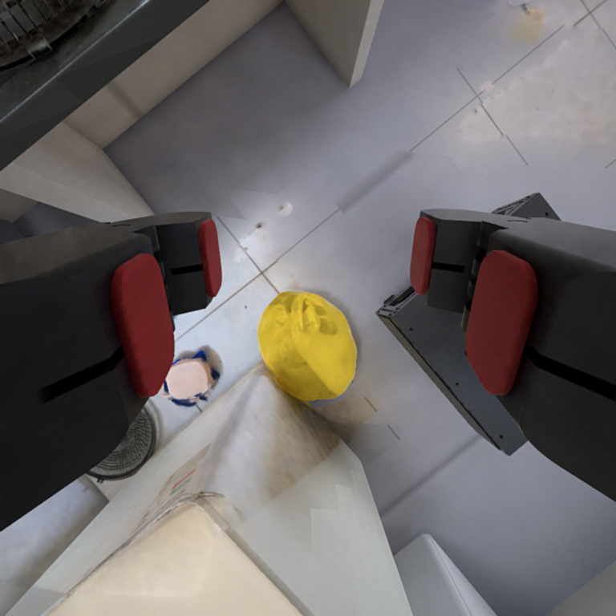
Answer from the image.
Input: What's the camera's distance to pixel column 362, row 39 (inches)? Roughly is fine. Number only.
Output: 38
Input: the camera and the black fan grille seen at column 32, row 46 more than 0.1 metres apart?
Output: yep
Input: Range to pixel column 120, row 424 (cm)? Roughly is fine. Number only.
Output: 7
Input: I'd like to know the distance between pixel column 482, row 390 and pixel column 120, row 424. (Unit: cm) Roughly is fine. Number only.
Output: 96
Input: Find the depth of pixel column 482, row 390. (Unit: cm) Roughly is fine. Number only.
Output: 85
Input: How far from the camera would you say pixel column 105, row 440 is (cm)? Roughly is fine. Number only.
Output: 7
